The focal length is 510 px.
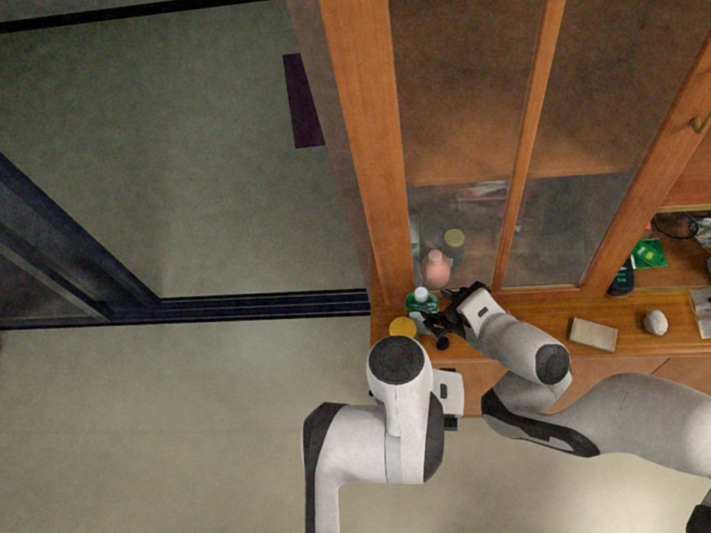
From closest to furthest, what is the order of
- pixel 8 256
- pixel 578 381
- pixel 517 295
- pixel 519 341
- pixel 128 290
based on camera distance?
pixel 519 341
pixel 517 295
pixel 578 381
pixel 8 256
pixel 128 290

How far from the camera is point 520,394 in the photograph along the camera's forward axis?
34.92 inches

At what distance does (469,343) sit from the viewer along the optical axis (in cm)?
96.2

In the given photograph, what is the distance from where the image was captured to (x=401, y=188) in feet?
3.020

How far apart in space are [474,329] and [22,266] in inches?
72.57

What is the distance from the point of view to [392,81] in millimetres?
715

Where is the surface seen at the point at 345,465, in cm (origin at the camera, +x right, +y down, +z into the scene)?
(-1.2, 24.2, 61.8)

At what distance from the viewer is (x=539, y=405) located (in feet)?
2.904

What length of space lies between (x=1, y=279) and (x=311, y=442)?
205.1cm

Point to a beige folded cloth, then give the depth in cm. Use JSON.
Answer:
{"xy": [589, 334], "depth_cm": 124.1}

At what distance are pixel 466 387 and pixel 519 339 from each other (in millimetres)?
818

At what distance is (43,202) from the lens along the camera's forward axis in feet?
5.706

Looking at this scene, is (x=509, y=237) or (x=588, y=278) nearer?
(x=509, y=237)

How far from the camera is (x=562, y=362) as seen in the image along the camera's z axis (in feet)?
2.739

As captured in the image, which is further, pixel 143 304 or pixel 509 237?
pixel 143 304

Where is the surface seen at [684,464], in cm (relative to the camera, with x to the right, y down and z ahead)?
(38.6, 23.2, 59.6)

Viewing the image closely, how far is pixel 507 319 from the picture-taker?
3.004 ft

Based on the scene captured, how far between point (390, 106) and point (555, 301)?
0.785 m
